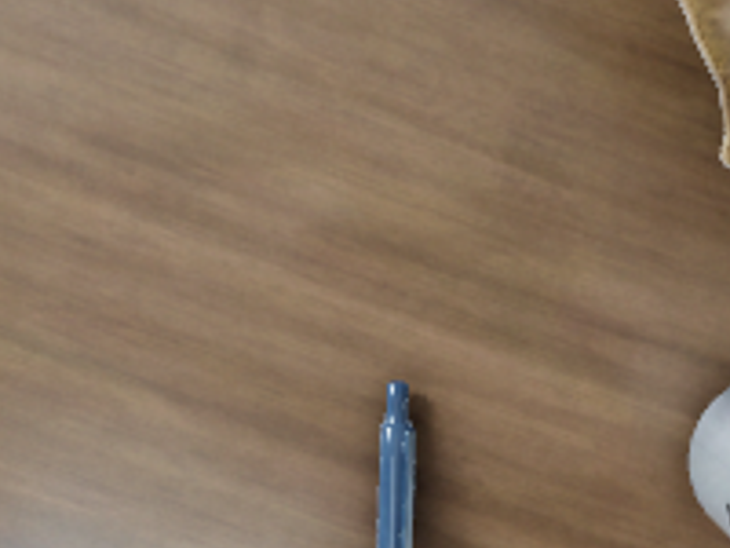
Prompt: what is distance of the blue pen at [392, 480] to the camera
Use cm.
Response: The blue pen at [392, 480] sits about 25.3 cm away.

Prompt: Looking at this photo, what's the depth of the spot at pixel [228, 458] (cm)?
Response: The camera is 26.4 cm from the spot at pixel [228, 458].

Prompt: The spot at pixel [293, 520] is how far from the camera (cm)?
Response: That's 26.5 cm.

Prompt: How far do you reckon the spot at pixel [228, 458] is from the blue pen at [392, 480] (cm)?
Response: Estimated: 5.4 cm.

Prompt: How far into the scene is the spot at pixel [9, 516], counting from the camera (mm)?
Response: Maybe 267 mm.

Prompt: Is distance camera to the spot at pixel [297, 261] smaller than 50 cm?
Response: Yes

